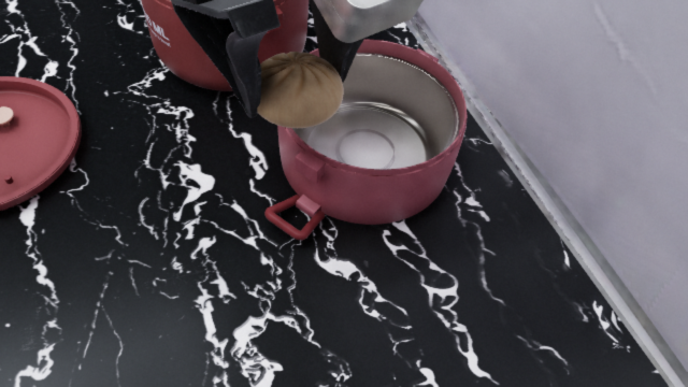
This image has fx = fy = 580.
<question>I'd like the distance from the camera to the beige round bun at pixel <311, 98>. Give it in mm. Just the number.</question>
<answer>344</answer>
<question>I need to know: is the round red container at pixel <386, 104> over 1200 mm from the camera? (Y/N)</question>
<answer>N</answer>
<question>Give me the range from the camera to point <89, 82>. Give it in mm. Just the number.</question>
<answer>523</answer>
